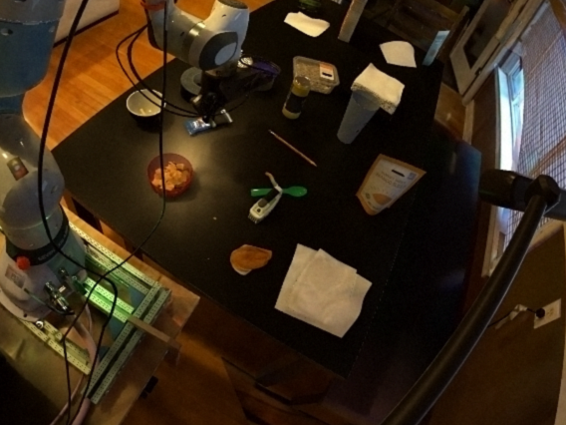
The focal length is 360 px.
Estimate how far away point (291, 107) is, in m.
1.118
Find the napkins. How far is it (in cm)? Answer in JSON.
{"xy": [317, 287], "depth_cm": 83.3}
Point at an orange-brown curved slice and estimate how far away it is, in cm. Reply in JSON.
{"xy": [249, 254], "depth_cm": 84.1}
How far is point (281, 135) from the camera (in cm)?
110.9
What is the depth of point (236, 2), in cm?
68.5
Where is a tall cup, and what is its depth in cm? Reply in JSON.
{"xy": [355, 112], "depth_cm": 103.6}
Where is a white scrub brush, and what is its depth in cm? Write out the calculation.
Position in the image: (276, 192)
Edge pixels: (251, 219), (281, 189)
Span in pixels = √((281 − 251)² + (219 − 189)²) = 42 px
Real span ≈ 10.9 cm
Distance = focal length × real span / span in pixels = 360 × 10.9 / 42 = 93.4 cm
